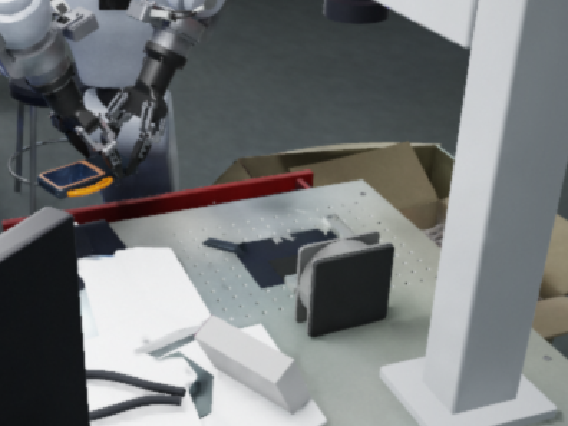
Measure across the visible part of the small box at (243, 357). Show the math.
Physical size ≈ 15.6 cm
Endpoints: (198, 330), (310, 397)
Size in the image = √((310 - 198)² + (397 - 330)²) = 131 px
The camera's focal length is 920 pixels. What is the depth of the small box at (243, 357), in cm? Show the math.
Depth = focal length × physical size / size in the image = 920 × 15.6 / 131 = 109.6 cm
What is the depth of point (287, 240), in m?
1.462
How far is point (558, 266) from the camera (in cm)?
174.8
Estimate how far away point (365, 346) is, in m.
1.219
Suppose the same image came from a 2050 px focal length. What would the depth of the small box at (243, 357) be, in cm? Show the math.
Depth = focal length × physical size / size in the image = 2050 × 15.6 / 131 = 244.1 cm
